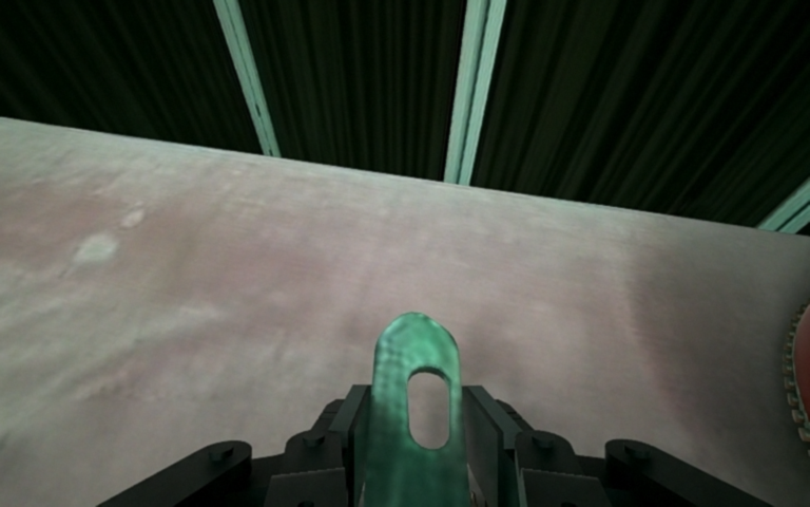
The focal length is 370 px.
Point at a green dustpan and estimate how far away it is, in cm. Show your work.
Pixel: (406, 463)
Opposite edges: (370, 409), (463, 409)
Size in the image = 463 - 370 = 93 px
Actual size ≈ 2.8 cm
Depth = focal length × actual size / size in the image = 370 × 2.8 / 93 = 11.1 cm
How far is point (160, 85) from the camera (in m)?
0.712
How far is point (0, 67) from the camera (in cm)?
50.8
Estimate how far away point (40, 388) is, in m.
0.182
